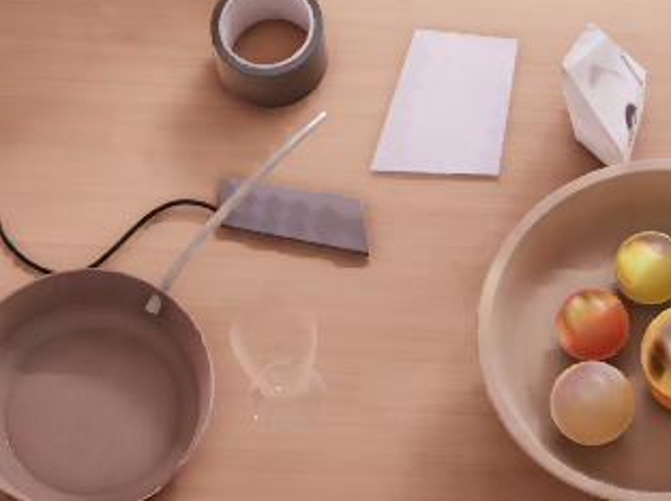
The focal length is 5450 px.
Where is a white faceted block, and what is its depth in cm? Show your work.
Location: (605, 84)
Edges: (564, 95), (642, 95)
Size in pixels = 642 − 564 = 78 px
Physical size ≈ 6.5 cm
Depth = focal length × physical size / size in pixels = 5450 × 6.5 / 78 = 454.2 cm
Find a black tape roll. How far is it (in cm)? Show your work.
Location: (299, 3)
Edges: (214, 53), (323, 29)
Size in pixels = √((323 − 214)² + (53 − 29)²) = 112 px
Physical size ≈ 9.1 cm
Depth = focal length × physical size / size in pixels = 5450 × 9.1 / 112 = 442.8 cm
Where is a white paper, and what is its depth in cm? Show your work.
Location: (457, 118)
Edges: (392, 98), (507, 114)
Size in pixels = √((507 − 392)² + (114 − 98)²) = 116 px
Physical size ≈ 9.6 cm
Depth = focal length × physical size / size in pixels = 5450 × 9.6 / 116 = 451.0 cm
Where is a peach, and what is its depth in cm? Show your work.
Location: (582, 405)
Edges: (551, 403), (634, 403)
Size in pixels = 634 − 551 = 83 px
Physical size ≈ 6.4 cm
Depth = focal length × physical size / size in pixels = 5450 × 6.4 / 83 = 420.2 cm
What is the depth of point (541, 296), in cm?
434.7
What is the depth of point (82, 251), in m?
4.461
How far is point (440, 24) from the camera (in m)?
4.523
